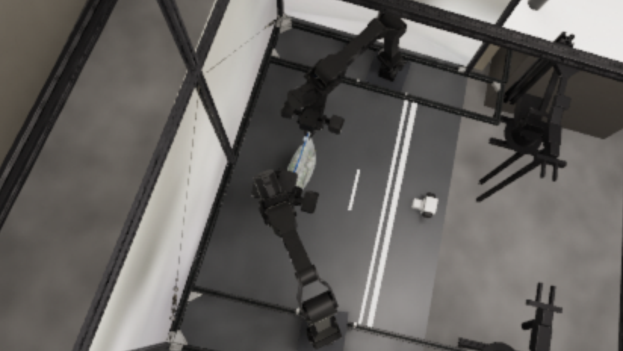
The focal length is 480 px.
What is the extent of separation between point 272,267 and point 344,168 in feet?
1.33

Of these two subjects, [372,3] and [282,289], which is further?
[282,289]

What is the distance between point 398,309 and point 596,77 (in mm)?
1438

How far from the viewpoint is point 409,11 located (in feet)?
2.11

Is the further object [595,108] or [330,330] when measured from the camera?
[595,108]

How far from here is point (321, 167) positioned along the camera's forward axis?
166.5cm

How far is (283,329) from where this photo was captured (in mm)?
1517

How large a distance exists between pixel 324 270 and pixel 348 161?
0.38 m

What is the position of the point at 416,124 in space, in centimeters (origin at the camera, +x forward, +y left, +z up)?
(172.0, -38.7, 18.6)

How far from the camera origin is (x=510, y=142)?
1.70 m

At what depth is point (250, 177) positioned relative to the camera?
1.65 m

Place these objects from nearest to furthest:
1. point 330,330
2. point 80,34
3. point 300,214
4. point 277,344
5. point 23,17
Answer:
point 80,34, point 330,330, point 277,344, point 300,214, point 23,17

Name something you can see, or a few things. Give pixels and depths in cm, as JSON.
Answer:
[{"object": "dark tumbler", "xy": [537, 2], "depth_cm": 182.4}]

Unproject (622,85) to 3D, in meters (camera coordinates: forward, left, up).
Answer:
(2.031, -1.430, 0.414)

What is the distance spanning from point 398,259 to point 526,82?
3.048ft

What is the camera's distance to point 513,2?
1338mm

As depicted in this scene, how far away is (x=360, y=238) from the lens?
160.0 cm

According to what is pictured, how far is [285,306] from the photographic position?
1535 mm
